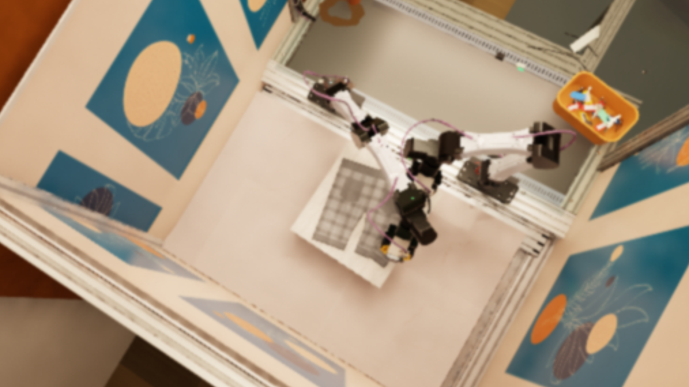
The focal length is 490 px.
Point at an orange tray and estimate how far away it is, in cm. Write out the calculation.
Position in the image: (584, 98)
Endpoints: (565, 85), (624, 133)
Apparent size = sqrt((624 - 565)^2 + (133 - 85)^2) = 76 px
Real size: about 25.1 cm
Distance = focal length * real size / apparent size = 490 * 25.1 / 76 = 161.8 cm
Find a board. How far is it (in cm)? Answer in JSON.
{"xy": [365, 271], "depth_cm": 161.5}
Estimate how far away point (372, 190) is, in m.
1.642
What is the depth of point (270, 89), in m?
1.861
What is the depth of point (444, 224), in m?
1.699
